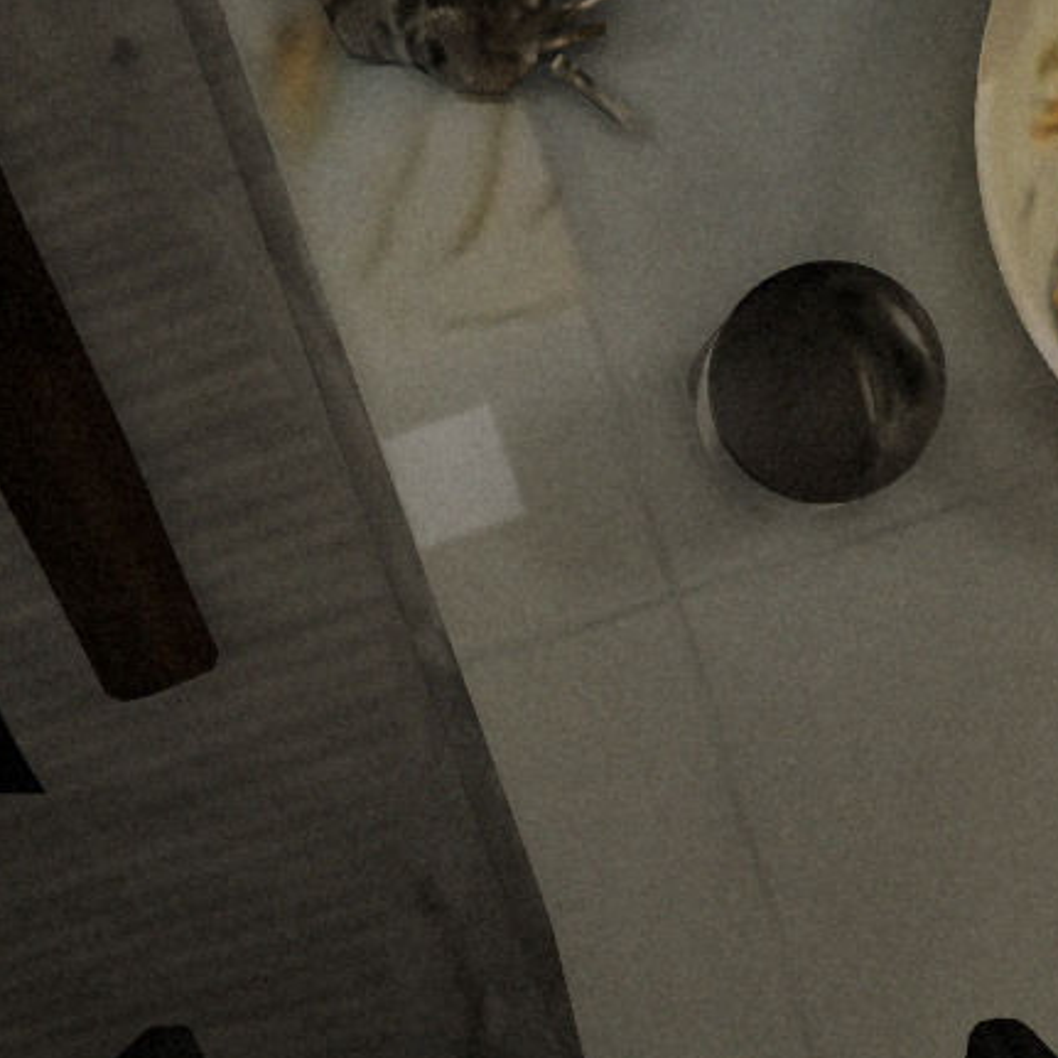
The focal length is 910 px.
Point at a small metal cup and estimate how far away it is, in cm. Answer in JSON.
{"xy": [850, 359], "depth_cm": 28.6}
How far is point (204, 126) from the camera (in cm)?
28.4
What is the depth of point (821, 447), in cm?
29.4
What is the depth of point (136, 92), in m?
0.28
